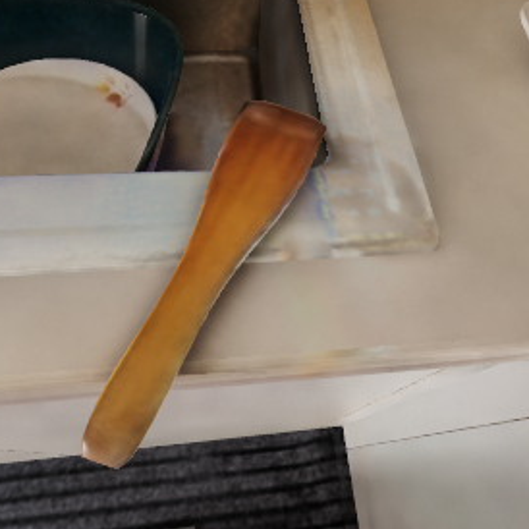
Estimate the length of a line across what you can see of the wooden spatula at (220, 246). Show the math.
Actual size ≈ 19.3 cm
Edges: (111, 466), (290, 108)
Size in pixels = √((290 − 111)² + (466 − 108)²) = 400 px
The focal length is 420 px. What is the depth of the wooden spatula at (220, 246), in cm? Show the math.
Distance from the camera = focal length × actual size / size in pixels = 420 × 19.3 / 400 = 20.3 cm
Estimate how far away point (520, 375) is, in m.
0.320
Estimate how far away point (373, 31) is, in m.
0.295
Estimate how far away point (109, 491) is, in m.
0.842
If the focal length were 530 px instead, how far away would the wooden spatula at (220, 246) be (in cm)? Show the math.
Distance from the camera = focal length × actual size / size in pixels = 530 × 19.3 / 400 = 25.6 cm
